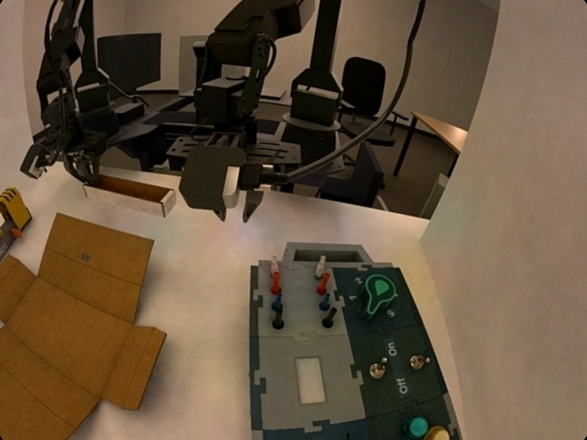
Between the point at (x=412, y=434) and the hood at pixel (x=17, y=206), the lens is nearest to the point at (x=412, y=434).
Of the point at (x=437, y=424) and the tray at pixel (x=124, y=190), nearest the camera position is the point at (x=437, y=424).
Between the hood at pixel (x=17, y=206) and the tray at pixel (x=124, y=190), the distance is 32.6 cm.
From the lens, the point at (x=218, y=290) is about 37.0 cm away.
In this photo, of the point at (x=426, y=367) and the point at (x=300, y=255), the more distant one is the point at (x=300, y=255).
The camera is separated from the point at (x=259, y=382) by 20.9 cm.
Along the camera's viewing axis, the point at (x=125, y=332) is 27.6 cm out.
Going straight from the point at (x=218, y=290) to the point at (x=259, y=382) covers 18.9 cm.
